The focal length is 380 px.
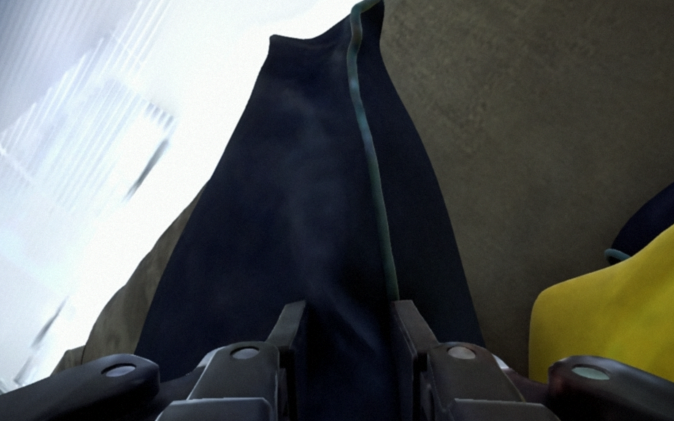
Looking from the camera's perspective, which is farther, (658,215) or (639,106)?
(639,106)

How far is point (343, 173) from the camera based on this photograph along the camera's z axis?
0.11m

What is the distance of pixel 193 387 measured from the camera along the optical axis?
0.07 metres

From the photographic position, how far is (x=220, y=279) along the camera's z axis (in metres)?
0.12

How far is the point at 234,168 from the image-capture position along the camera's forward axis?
13.5cm

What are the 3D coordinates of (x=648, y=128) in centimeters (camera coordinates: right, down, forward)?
(18.9, -5.0, 22.6)

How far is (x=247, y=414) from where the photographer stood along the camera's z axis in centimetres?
4.0

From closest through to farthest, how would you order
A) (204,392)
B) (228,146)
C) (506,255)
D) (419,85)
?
1. (204,392)
2. (228,146)
3. (506,255)
4. (419,85)

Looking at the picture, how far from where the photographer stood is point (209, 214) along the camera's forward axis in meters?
0.13

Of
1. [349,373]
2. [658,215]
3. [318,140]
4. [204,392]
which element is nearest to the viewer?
[204,392]

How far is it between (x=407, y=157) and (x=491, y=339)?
0.719 ft

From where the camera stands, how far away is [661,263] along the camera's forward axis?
0.13 m

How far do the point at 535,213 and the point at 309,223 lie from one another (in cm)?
21.2

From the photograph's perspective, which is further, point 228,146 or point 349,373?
point 228,146

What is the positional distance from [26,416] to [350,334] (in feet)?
0.21

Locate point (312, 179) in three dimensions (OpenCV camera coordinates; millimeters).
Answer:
(-7, -9, 111)

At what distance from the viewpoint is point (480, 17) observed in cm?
27.4

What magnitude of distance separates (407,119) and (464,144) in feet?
0.51

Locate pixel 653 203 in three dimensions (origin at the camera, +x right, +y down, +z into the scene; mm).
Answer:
(156, -4, 184)

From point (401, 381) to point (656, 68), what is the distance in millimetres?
256

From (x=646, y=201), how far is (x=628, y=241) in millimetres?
67

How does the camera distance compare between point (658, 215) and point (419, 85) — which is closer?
point (658, 215)

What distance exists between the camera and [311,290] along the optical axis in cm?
10.4
